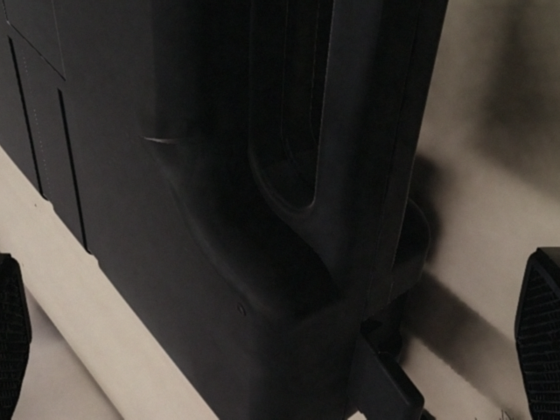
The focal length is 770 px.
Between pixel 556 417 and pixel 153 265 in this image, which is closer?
pixel 556 417

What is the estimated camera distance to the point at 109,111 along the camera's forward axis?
0.213 metres

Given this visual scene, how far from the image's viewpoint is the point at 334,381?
0.714 feet

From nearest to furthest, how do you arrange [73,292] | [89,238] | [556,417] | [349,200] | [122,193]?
[556,417], [349,200], [122,193], [89,238], [73,292]

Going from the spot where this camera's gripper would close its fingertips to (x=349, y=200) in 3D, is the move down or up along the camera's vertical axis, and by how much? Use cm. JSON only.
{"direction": "up", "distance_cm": 2.0}

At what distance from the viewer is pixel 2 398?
0.443ft

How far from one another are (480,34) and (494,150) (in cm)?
2.8

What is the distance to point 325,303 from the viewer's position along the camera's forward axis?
18.9cm

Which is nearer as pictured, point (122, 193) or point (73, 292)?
point (122, 193)

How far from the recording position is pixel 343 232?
17.7 centimetres

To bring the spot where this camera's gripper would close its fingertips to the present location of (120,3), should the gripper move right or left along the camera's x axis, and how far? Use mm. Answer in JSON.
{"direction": "left", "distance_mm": 36}

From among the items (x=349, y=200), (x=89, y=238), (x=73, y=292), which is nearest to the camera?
(x=349, y=200)

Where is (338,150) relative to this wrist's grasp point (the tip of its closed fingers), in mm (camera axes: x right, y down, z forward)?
(14, -30, 16)

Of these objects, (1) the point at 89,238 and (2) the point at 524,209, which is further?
(1) the point at 89,238

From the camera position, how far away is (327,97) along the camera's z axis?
0.526 ft

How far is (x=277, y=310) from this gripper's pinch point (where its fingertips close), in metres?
0.036

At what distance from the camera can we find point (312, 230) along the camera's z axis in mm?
187

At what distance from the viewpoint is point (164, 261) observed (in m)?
0.224

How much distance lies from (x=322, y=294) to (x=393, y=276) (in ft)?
0.082

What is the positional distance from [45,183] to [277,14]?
16.1 centimetres

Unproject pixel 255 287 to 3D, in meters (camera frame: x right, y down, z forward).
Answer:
(-0.006, 0.019, 0.186)

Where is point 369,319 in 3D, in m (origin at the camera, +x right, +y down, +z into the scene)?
(0.025, 0.031, 0.221)

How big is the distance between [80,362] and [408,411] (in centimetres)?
52.4

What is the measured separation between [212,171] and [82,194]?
8.9cm

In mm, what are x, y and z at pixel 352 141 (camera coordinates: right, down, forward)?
(15, -14, 160)

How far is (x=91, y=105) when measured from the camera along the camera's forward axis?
0.222m

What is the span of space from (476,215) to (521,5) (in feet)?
0.187
